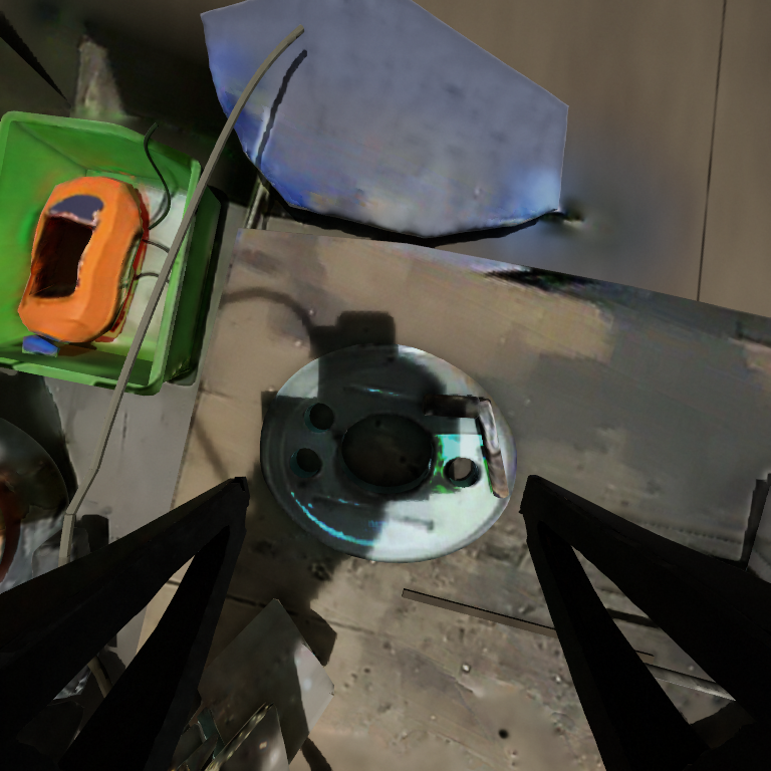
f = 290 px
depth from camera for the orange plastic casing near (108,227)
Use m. 0.440 m
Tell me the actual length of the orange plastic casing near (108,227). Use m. 0.255 m
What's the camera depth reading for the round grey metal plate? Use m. 0.221 m
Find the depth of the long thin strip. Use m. 0.231 m
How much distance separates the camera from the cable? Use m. 0.335 m
